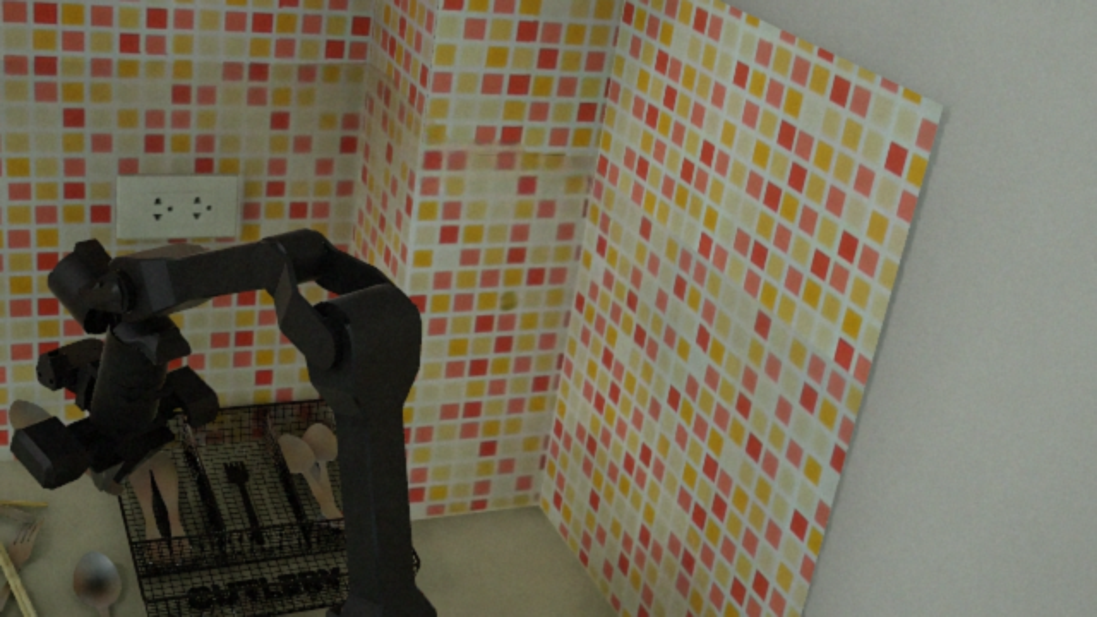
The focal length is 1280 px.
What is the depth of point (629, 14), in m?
1.191
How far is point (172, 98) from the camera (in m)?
1.256
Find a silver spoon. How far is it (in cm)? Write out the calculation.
Location: (89, 585)
Opposite edges: (74, 572), (119, 593)
Span in pixels = sqrt((119 - 74)^2 + (593 - 572)^2) = 50 px
Physical span: about 4.8 cm
Distance = focal length * physical span / span in pixels = 1280 * 4.8 / 50 = 122.9 cm
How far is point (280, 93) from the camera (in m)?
1.298
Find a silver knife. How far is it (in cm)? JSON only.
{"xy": [158, 473], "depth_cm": 136.3}
